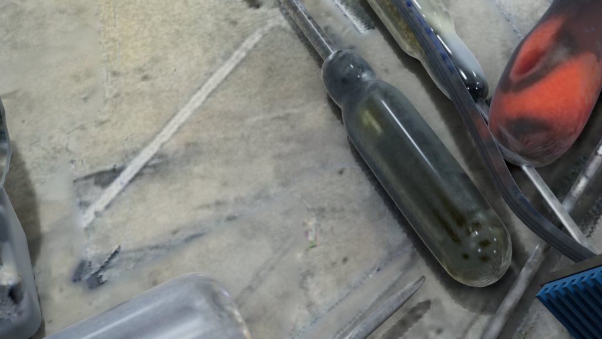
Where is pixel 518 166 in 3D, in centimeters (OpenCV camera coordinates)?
(6.5, -0.1, 42.4)

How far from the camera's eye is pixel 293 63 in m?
0.458

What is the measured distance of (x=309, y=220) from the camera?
1.383ft

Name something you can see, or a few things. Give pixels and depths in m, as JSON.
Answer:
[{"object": "dark green handled screwdriver", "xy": [485, 254], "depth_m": 0.385}, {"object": "dark grey cord", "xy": [502, 183], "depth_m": 0.388}]

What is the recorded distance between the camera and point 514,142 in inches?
15.90

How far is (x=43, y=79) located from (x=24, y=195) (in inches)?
1.82

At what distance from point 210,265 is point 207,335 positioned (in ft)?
0.208

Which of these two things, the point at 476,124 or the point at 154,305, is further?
the point at 476,124

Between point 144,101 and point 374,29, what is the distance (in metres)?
0.079

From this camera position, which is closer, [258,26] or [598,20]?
[598,20]

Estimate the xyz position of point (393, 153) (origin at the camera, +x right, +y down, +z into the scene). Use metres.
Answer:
(0.027, -0.005, 0.409)

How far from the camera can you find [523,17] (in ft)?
1.502

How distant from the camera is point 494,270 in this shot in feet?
1.267

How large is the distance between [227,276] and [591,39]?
12.8 centimetres

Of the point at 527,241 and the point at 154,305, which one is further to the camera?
the point at 527,241

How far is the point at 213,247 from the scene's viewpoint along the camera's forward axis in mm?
420

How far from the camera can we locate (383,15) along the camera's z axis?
45.1cm

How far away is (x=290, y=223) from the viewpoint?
42.2 centimetres
